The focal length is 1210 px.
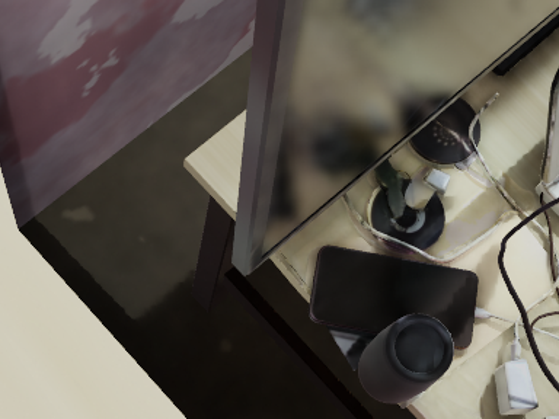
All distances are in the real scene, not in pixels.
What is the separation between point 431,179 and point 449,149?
43mm

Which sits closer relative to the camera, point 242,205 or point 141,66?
point 242,205

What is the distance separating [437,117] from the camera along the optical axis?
1.302 metres

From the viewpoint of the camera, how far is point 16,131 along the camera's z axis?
1497 millimetres

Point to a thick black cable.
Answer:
(530, 341)

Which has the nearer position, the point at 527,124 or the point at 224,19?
the point at 527,124

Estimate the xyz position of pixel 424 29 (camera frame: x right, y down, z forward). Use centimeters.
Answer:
(11.7, -14.6, 98.0)

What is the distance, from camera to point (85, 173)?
1822 millimetres

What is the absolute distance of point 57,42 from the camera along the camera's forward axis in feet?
4.524

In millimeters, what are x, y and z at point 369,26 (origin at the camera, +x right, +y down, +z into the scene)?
(64, -131, 868)

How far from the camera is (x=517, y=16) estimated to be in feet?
3.903

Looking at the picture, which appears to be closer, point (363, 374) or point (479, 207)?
point (363, 374)

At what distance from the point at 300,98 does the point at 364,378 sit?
386 millimetres

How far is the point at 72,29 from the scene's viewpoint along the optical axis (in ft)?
4.527

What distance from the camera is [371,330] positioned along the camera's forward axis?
3.983 feet

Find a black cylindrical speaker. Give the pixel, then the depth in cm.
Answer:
[412,361], 104.8 cm

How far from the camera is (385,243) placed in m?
1.251

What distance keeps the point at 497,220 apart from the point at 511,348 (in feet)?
0.475

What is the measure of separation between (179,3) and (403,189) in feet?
1.499
